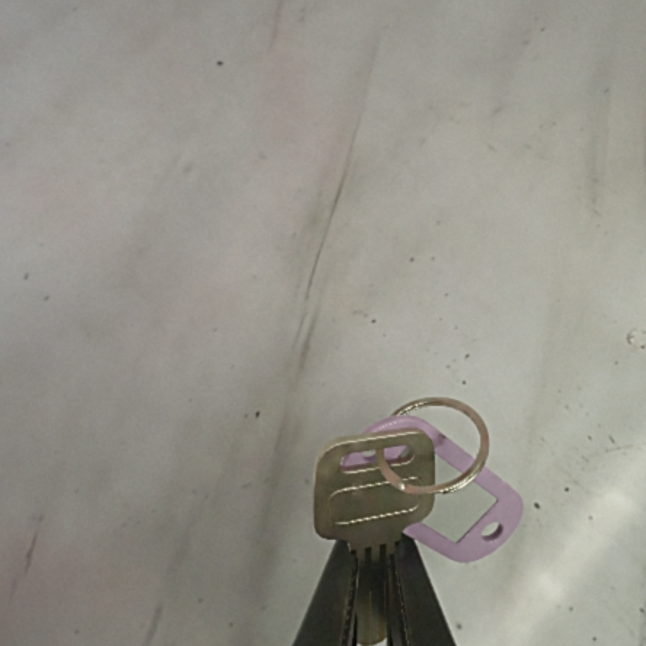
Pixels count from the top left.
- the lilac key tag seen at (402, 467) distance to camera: 7.7 cm.
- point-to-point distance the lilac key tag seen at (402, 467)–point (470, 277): 11.1 cm.
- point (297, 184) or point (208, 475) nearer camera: Point (208, 475).
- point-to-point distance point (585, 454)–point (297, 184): 15.8 cm.
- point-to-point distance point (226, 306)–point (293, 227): 4.3 cm.
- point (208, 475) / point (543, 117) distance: 20.4 cm.
